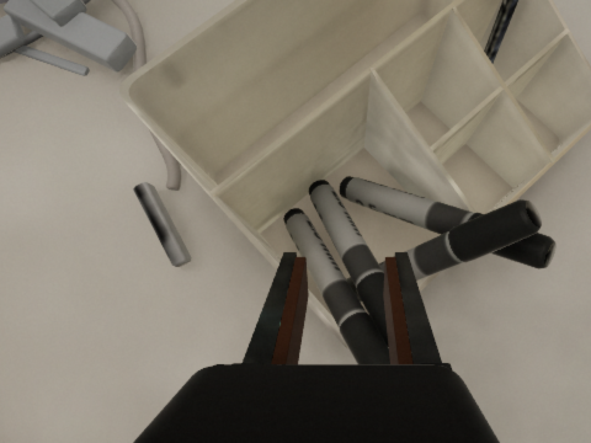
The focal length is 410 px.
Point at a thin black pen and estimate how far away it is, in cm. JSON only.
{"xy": [500, 27], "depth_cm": 25.9}
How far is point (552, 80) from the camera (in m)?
0.279
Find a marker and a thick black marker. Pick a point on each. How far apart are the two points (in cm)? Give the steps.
Marker: pixel (314, 247), depth: about 25.0 cm
Thick black marker: pixel (468, 235), depth: about 19.8 cm
Offset in the image plane: about 8.0 cm
Depth offset = 25.0 - 19.8 = 5.2 cm
Total distance = sqrt(offset in the image plane^2 + depth offset^2) = sqrt(8.0^2 + 5.2^2) = 9.5 cm
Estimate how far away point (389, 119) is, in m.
0.235
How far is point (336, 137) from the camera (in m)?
0.250
